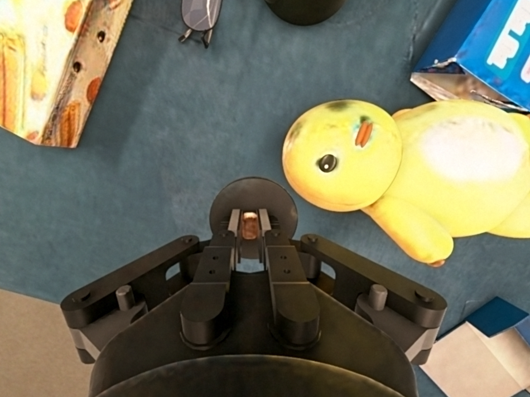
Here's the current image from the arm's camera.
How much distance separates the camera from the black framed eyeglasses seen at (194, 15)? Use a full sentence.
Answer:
The black framed eyeglasses appear at a camera distance of 21.3 centimetres.
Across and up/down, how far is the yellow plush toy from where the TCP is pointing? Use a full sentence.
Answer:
The alignment correction needed for the yellow plush toy in the gripper's own frame is 10.7 centimetres right and 3.3 centimetres up.
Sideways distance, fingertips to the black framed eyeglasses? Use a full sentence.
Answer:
To line the gripper up with the black framed eyeglasses, it needs to move 5.4 centimetres left.
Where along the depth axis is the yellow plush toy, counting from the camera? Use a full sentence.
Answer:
The distance from the camera to the yellow plush toy is 16.6 centimetres.
